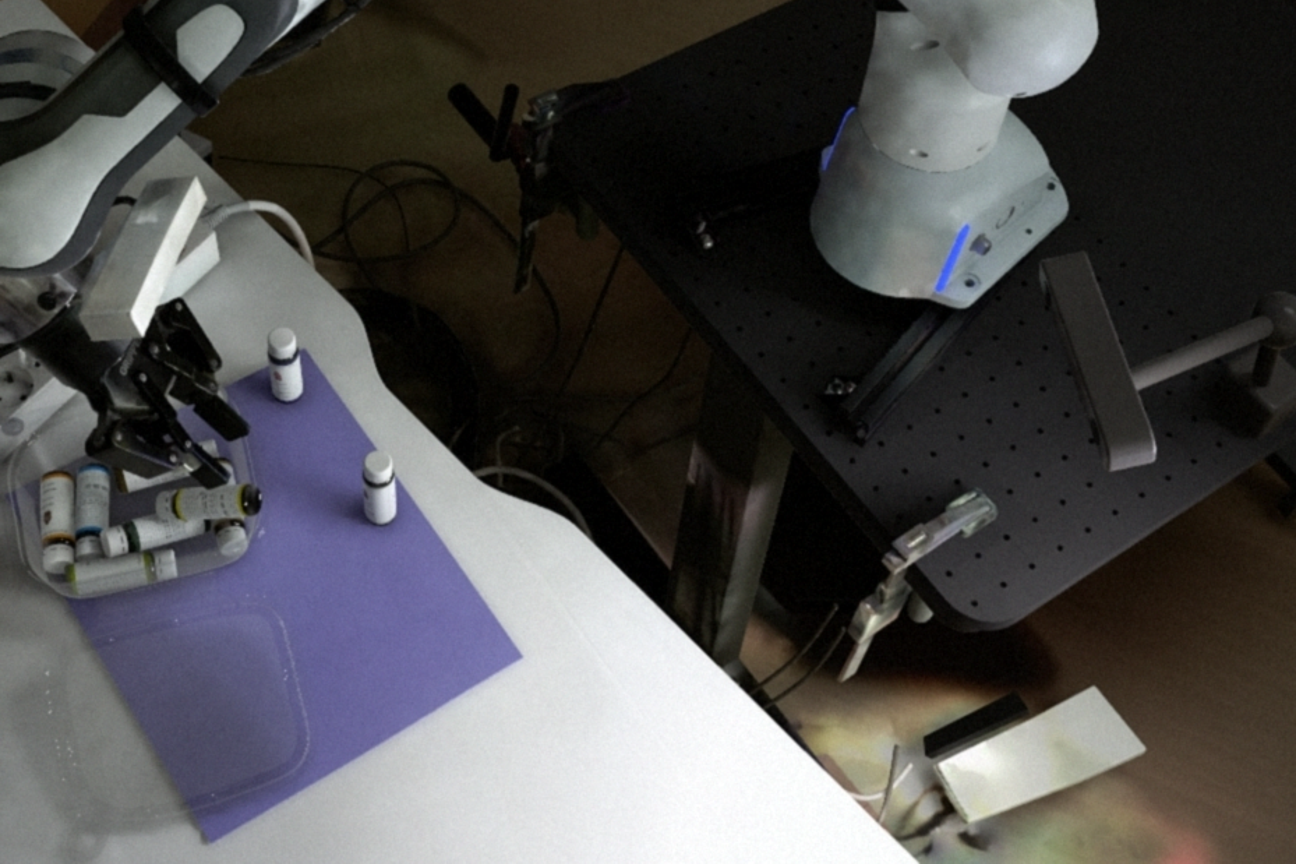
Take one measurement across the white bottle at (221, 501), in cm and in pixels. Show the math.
Actual size ≈ 6.6 cm
Opposite edges: (171, 505), (261, 499)
Size in the image = √((261 - 171)² + (505 - 499)²) = 90 px
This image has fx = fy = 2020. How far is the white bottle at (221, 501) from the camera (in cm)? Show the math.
Distance = focal length · actual size / size in the image = 2020 · 6.6 / 90 = 148.1 cm
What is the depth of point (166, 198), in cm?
132.4
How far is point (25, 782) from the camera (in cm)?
140.8
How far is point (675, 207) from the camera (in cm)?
168.5
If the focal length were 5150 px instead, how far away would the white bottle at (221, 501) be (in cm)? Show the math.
Distance = focal length · actual size / size in the image = 5150 · 6.6 / 90 = 377.7 cm
